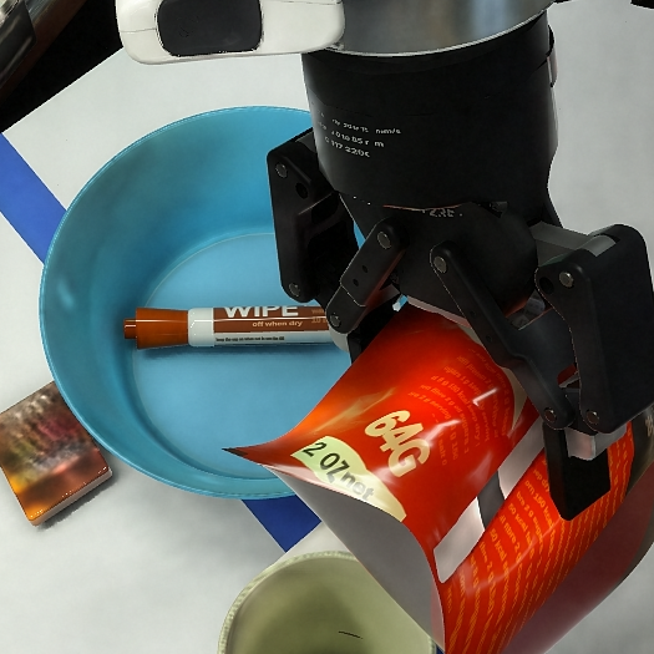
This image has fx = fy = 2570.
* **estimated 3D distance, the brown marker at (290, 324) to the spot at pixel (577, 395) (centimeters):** 34
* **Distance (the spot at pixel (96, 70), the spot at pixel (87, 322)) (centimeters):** 15
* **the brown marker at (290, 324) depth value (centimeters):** 111
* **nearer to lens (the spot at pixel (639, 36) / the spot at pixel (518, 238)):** spot at pixel (518, 238)
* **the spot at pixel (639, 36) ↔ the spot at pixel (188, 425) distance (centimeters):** 28
